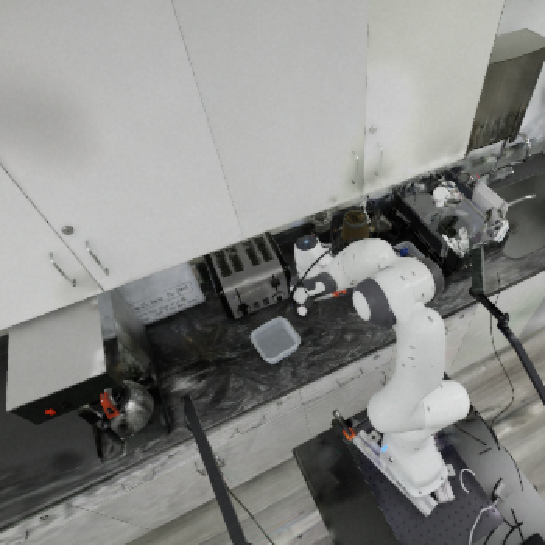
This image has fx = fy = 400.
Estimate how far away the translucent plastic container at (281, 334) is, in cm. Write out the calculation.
True span ≈ 14.8 cm
Edges: (258, 351), (292, 328)
Span in the image = √((292 - 258)² + (351 - 328)²) = 41 px
Depth = focal length × true span / span in the image = 400 × 14.8 / 41 = 144.4 cm
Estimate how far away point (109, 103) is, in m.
0.784
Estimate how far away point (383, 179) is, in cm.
128.4
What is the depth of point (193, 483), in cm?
163.3
